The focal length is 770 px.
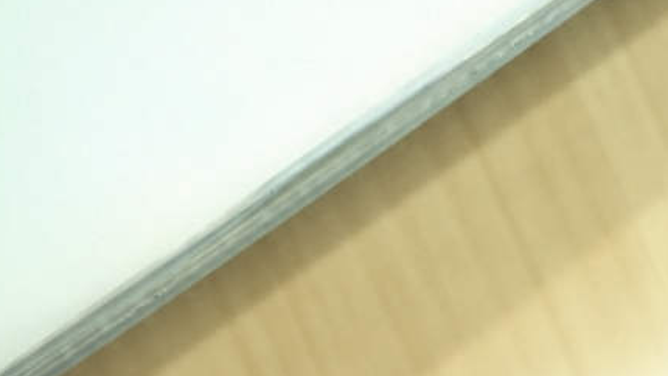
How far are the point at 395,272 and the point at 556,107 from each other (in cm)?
3.1

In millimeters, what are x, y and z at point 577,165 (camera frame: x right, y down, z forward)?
(32, -3, 98)

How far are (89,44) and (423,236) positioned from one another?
48mm

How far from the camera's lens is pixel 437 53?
69 mm

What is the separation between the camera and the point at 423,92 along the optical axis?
0.08m

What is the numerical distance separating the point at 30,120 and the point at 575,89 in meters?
0.06

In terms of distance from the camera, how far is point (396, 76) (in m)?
0.07

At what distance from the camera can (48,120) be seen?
0.241 ft

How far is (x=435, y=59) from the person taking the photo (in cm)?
6.9

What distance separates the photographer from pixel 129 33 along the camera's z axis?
0.07m

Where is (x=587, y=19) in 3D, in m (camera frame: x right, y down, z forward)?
(0.034, -0.022, 0.098)

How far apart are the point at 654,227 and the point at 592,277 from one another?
0.035 feet

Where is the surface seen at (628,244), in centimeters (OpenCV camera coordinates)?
(3.9, 0.8, 9.7)

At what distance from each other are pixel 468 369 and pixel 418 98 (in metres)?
0.04

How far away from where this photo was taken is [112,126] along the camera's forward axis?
73 mm

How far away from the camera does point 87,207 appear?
7.3cm

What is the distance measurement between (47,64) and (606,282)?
0.07 m

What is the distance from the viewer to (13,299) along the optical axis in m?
0.07
